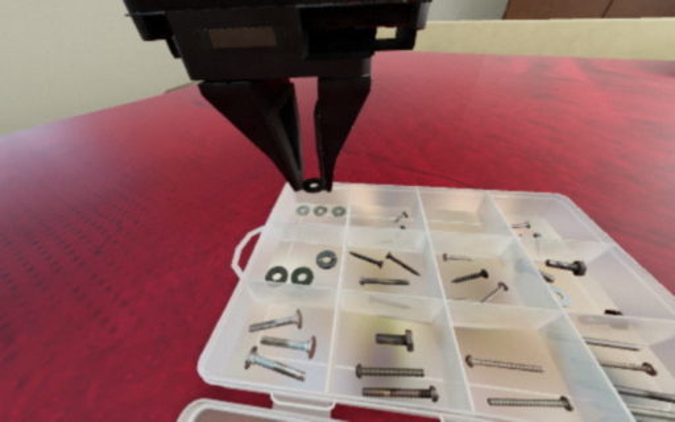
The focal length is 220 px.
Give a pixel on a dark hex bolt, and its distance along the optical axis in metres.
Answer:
(410, 344), 0.117 metres

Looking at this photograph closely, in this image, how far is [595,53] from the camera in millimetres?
749

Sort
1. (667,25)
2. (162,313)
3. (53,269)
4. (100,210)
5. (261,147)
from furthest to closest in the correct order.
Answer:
(667,25), (100,210), (53,269), (162,313), (261,147)

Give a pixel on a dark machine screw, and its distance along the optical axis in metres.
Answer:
(410, 394), 0.106 metres

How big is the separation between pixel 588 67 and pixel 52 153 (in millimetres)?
1223

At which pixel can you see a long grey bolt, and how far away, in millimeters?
(501, 402), 104 millimeters

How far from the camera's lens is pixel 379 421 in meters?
0.105

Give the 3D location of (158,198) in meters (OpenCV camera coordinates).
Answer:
(-0.195, -0.014, 0.238)

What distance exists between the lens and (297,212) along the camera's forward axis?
208 millimetres

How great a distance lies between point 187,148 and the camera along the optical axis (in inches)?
12.74

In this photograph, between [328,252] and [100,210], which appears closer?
[328,252]

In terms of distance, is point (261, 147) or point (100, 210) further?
point (100, 210)

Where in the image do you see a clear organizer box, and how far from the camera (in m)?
(516, 339), 0.126 m

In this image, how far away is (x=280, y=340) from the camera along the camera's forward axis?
0.124 meters

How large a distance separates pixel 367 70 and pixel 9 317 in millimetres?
270

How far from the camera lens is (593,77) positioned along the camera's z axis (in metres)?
0.562

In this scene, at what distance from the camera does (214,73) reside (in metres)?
0.081

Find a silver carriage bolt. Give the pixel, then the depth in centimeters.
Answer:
[270,364], 11.5 centimeters

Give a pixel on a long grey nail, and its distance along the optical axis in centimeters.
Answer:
(634, 412), 10.0 centimeters

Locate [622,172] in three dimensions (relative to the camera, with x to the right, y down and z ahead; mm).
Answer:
(326, -44, 250)

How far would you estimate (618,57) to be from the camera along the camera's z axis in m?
0.730

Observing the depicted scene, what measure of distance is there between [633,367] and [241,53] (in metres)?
0.232

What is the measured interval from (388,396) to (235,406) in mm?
70
